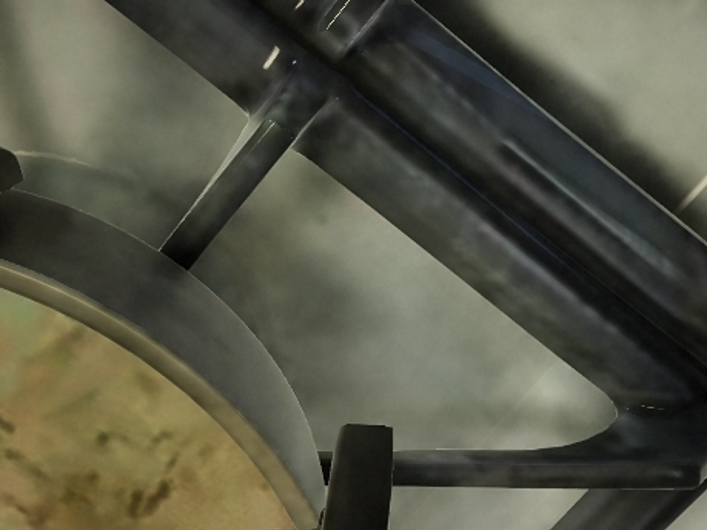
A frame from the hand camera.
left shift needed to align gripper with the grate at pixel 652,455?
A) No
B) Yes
A
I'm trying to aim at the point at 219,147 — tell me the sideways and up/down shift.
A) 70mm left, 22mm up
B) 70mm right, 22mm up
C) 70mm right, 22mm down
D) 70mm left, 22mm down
A
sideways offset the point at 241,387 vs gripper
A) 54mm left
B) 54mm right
A
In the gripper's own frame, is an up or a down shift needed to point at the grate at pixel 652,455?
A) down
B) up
A
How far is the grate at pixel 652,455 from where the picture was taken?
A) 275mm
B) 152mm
A
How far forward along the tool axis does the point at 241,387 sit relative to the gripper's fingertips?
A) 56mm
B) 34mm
A
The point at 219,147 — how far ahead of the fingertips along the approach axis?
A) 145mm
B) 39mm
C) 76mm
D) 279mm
A
